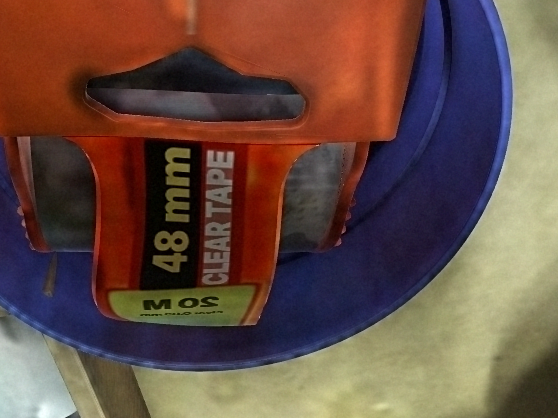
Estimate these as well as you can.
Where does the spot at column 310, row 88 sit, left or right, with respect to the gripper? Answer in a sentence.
The answer is right.
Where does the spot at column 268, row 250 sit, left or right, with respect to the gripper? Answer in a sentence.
The answer is right.
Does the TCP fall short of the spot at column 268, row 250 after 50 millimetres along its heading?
no
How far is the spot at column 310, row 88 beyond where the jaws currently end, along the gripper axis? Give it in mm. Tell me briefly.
Roughly 31 millimetres.
